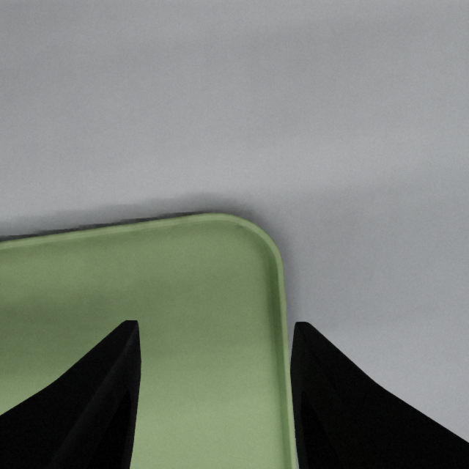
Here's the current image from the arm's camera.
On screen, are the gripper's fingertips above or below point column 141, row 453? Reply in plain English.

The gripper's fingertips appear above point column 141, row 453 in the picture.

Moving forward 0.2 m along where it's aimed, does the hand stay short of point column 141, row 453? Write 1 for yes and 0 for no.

0

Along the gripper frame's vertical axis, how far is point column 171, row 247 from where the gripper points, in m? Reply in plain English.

The up/down move of the end effector in its own frame that lines it up with point column 171, row 247 is 0.054 m down.

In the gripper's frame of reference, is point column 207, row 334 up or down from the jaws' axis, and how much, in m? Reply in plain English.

The TCP, moving up or down in the end effector's frame to center on point column 207, row 334, needs to go 0.110 m down.

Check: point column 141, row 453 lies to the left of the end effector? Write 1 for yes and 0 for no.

1

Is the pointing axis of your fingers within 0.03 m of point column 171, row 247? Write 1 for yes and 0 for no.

0

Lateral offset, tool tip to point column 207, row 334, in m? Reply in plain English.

Laterally, point column 207, row 334 lies away from the gripper tips by 0.008 m to the left.

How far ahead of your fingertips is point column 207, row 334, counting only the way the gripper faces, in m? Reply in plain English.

The along-axis distance from the fingertips to point column 207, row 334 works out to 0.135 m.

